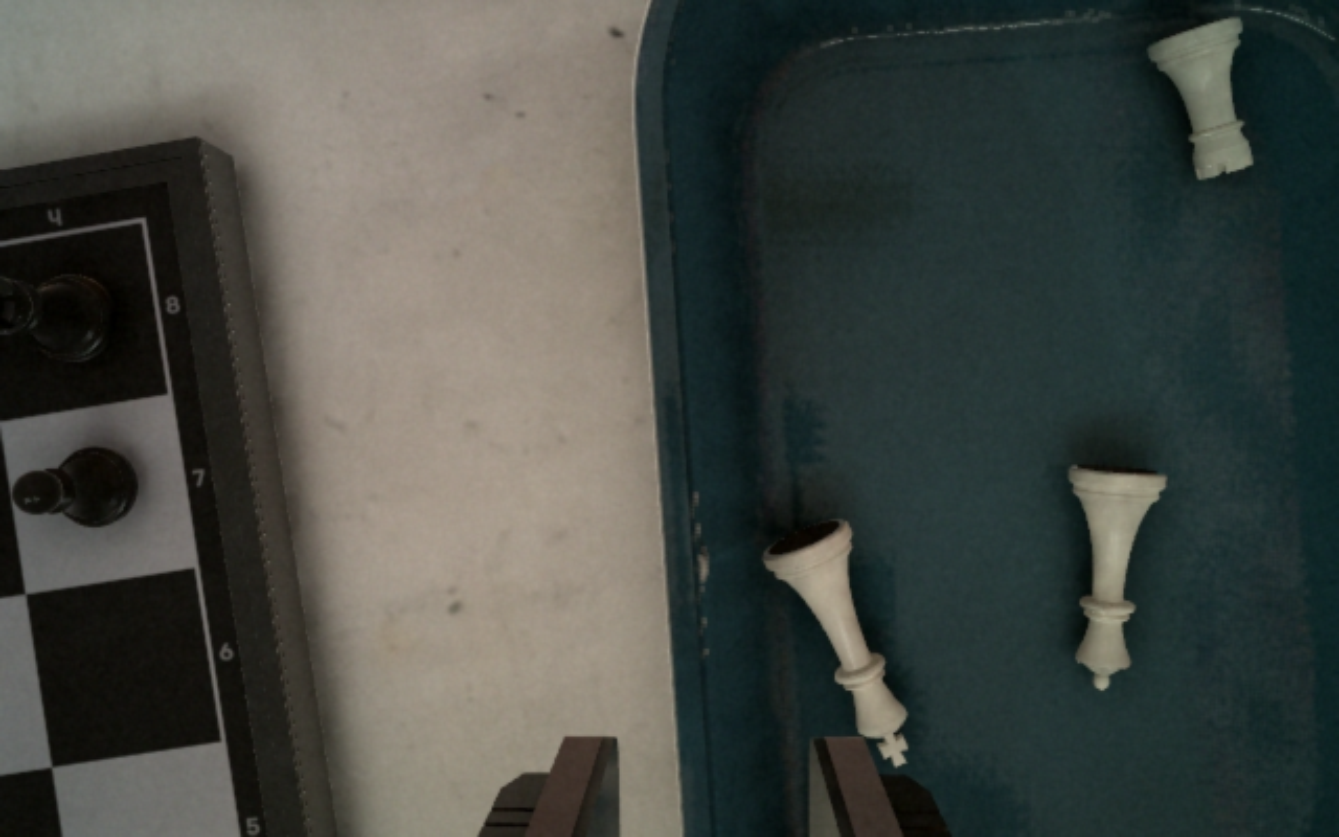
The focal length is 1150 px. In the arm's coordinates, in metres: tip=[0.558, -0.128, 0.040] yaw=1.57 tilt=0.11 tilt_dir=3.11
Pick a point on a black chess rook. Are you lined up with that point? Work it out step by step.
Black chess rook: pixel (82, 308)
Going straight down, the gripper lands at: (714, 754)
Offset right in the image ~ -0.123 m
Offset up in the image ~ 0.076 m
Image right, in the arm's axes = (cos(yaw), sin(yaw)) = (cos(1.57), sin(1.57)) = (0.001, 1.000)
Image up, in the arm's axes = (-sin(yaw), cos(yaw)) = (-1.000, 0.001)
Move = offset right * image right + offset up * image up = -0.123 * (0.001, 1.000) + 0.076 * (-1.000, 0.001) = (-0.076, -0.123) m
New position = tip + move = (0.558, -0.128) + (-0.076, -0.123) = (0.482, -0.251) m
Length of the move = sqrt((-0.076)**2 + (-0.123)**2) = 0.145 m
Lined up (within 0.02 m)? 0.145 >= 0.02, so no
